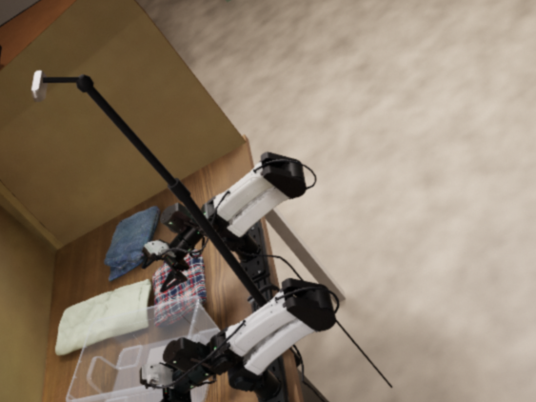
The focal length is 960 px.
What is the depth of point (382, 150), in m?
3.980
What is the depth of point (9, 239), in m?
3.122
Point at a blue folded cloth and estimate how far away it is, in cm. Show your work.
Pixel: (126, 259)
Edge pixels: (118, 277), (142, 211)
Size in the image = √((142 - 118)² + (277 - 211)²) = 70 px
Real size ≈ 23.9 cm
Distance from the camera = focal length × real size / size in the image = 960 × 23.9 / 70 = 327.8 cm
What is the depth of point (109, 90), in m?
2.970
